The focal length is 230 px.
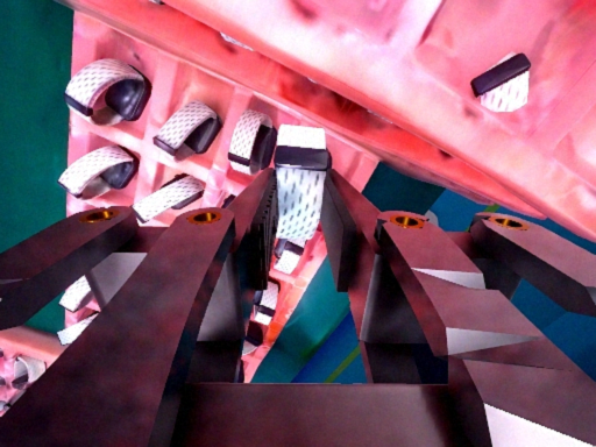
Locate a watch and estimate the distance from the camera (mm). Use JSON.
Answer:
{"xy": [295, 167], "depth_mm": 90}

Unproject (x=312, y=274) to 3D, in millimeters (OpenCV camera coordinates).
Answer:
(20, 68, 307)

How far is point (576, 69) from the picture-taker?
10.3 centimetres

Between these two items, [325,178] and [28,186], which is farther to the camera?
[28,186]

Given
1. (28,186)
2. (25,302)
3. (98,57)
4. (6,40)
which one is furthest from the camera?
(28,186)

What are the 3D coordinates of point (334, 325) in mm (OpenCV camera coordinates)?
(64, 177, 395)

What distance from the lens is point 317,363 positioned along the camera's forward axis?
4.984 feet

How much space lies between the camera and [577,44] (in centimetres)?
10.5

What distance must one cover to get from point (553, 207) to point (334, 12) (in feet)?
0.510

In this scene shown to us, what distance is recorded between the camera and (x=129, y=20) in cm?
15.9

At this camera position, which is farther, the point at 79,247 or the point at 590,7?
the point at 590,7

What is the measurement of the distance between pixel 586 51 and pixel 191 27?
21.9cm

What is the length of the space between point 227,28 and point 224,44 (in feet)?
0.191

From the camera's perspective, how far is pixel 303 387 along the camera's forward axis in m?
0.020

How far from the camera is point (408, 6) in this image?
95 mm

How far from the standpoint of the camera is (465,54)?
0.112 m

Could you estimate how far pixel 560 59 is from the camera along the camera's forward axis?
0.355ft

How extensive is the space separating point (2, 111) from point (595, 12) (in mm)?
524
